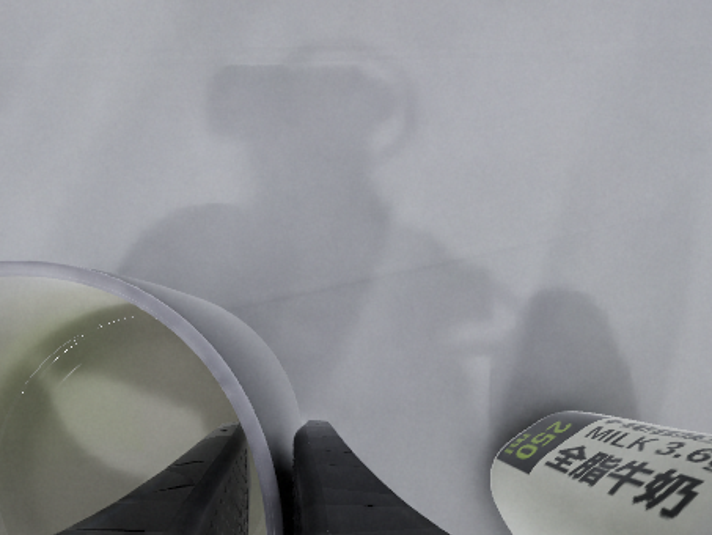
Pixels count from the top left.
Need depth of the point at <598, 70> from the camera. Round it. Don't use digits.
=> twenty-four centimetres
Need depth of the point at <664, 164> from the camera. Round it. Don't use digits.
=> twenty-three centimetres
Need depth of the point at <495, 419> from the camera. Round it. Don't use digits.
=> twenty centimetres
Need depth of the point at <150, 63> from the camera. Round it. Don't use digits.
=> twenty-two centimetres
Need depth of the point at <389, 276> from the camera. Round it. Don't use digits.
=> twenty-one centimetres
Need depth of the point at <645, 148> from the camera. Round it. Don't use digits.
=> twenty-three centimetres
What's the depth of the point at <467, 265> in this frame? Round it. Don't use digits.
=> twenty-one centimetres
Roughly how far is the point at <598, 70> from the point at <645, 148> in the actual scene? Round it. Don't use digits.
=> four centimetres
